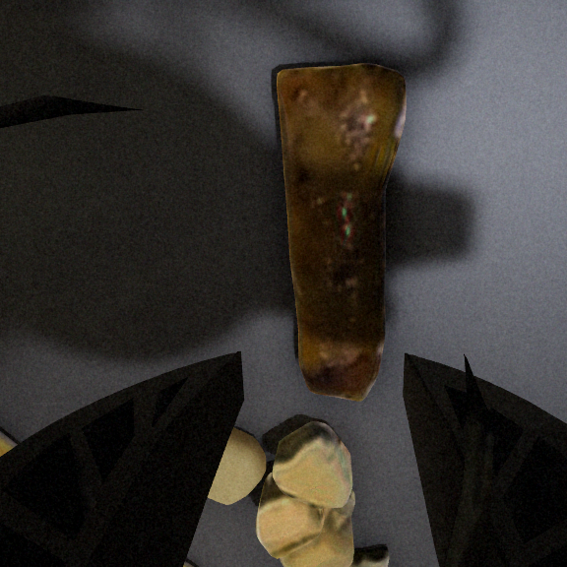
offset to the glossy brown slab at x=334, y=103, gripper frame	Right 2 millimeters, up 57 millimeters, forward 27 millimeters
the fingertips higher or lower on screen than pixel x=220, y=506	Higher
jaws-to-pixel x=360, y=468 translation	Right 9 millimeters, down 50 millimeters, forward 42 millimeters
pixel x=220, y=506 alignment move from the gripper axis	Left 34 millimeters, down 65 millimeters
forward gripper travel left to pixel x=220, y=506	42 millimeters
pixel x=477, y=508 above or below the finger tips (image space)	Below
